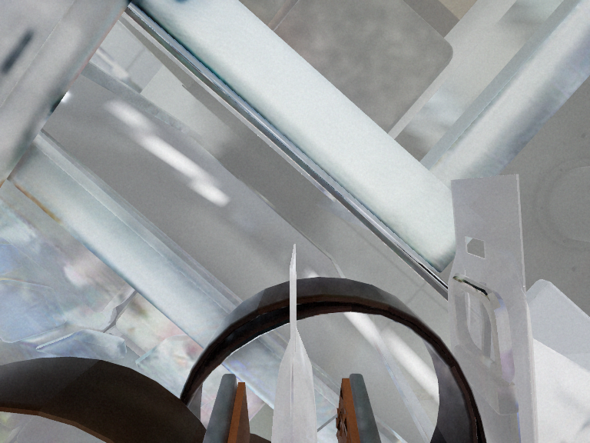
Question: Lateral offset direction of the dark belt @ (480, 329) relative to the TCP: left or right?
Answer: Right

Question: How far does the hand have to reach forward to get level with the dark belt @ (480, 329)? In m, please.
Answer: 0.038 metres

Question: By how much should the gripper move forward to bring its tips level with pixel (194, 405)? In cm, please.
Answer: 3.9 centimetres

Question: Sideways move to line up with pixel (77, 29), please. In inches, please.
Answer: 3.6 inches left

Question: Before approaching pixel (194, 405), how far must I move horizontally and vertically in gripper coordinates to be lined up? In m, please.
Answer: 0.048 metres left; 0.056 metres down

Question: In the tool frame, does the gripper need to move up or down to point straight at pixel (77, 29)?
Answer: Up

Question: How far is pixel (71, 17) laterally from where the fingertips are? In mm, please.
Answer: 90 millimetres left

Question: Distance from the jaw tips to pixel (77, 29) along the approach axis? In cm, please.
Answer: 9.6 centimetres

